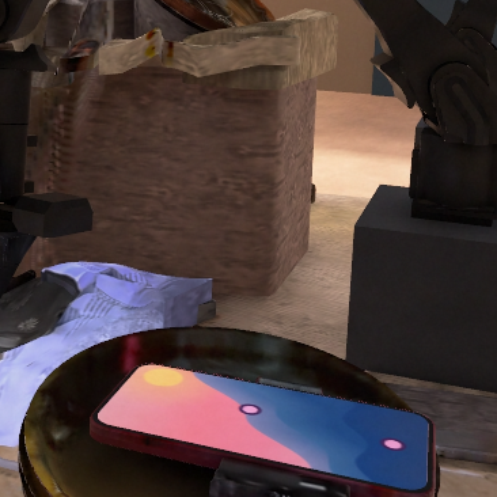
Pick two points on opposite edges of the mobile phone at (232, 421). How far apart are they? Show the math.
Physical span ≈ 15.3 cm
Edge pixels: (108, 394), (435, 467)
Apparent span = √((435 − 108)² + (467 − 394)²) = 335 px
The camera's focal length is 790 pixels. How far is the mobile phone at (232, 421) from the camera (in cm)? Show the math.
Distance = focal length × physical span / apparent span = 790 × 15.3 / 335 = 36.1 cm
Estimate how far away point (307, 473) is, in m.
0.333
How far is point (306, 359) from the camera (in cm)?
45.7
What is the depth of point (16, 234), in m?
0.656
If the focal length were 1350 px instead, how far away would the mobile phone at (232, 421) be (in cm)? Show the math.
Distance = focal length × physical span / apparent span = 1350 × 15.3 / 335 = 61.7 cm
